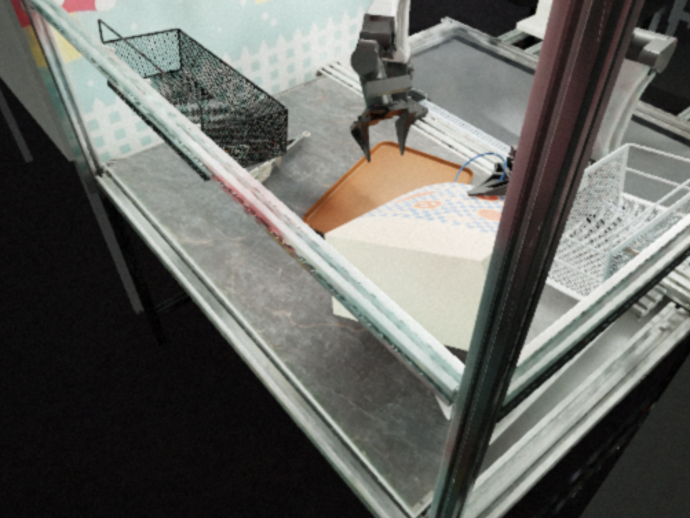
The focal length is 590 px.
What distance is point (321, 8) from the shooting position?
1.696 metres

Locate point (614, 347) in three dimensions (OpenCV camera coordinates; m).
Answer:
(0.532, 0.175, 1.178)

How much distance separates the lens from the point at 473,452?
565 millimetres

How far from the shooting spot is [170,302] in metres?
1.961

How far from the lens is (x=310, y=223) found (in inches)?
51.85

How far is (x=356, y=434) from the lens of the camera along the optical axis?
3.180ft

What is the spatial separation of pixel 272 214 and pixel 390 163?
0.810 meters

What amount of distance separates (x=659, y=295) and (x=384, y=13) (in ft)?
2.636

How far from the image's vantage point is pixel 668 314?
119.3 cm

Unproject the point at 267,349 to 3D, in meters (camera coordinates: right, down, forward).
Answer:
(-0.143, 0.167, 1.101)

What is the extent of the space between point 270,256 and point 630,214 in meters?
0.696

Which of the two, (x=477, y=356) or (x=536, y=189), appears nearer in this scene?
(x=536, y=189)

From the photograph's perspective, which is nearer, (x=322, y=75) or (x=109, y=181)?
(x=109, y=181)

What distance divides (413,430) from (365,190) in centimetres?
61.3

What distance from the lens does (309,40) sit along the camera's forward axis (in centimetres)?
173.4

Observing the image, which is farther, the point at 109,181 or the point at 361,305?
the point at 109,181

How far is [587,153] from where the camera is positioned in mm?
331

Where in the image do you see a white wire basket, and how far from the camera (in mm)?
(552, 283), 754 mm

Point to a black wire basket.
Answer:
[181,94]
